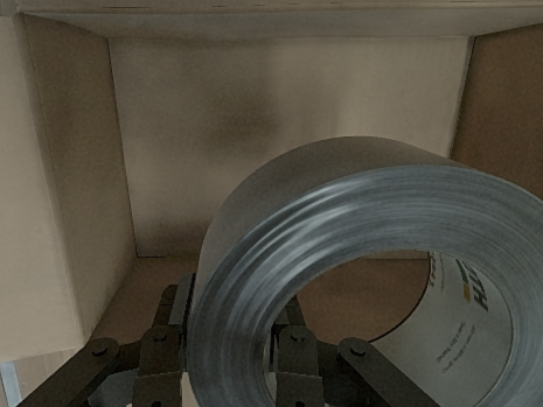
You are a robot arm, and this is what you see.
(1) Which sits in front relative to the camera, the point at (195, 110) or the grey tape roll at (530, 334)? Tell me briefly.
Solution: The closer one is the grey tape roll at (530, 334).
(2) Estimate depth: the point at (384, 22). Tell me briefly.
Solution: The camera is 21.3 centimetres from the point at (384, 22).
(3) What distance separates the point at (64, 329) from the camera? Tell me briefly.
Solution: 21.4 centimetres from the camera.
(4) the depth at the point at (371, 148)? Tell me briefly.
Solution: 12.3 centimetres, roughly.
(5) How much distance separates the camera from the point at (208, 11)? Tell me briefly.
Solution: Approximately 16.0 centimetres.
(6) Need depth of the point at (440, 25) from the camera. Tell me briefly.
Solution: Roughly 22.9 centimetres from the viewpoint.
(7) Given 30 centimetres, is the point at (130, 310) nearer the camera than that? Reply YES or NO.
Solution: YES
